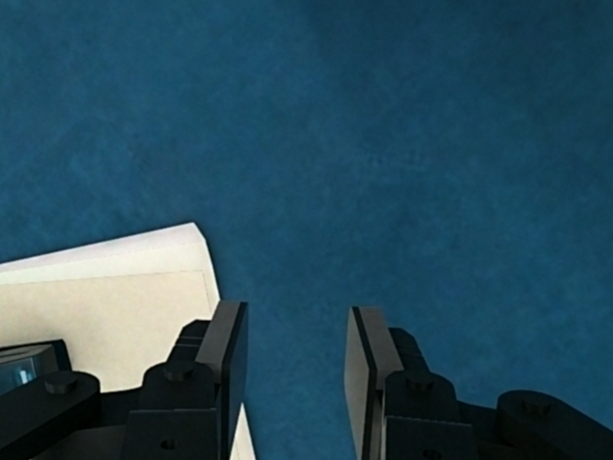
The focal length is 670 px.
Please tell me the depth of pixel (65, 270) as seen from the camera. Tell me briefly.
The distance from the camera to pixel (65, 270) is 0.432 metres.
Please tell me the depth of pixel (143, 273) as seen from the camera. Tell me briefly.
The distance from the camera to pixel (143, 273) is 0.418 metres.
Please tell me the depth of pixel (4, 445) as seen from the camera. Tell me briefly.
The distance from the camera to pixel (4, 445) is 0.091 metres.
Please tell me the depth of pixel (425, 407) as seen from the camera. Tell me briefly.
The distance from the camera to pixel (425, 407) is 0.107 metres.
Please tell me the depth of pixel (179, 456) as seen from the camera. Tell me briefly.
The distance from the camera to pixel (179, 456) is 0.082 metres.
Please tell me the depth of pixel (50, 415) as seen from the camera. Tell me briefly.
The distance from the camera to pixel (50, 415) is 0.099 metres.
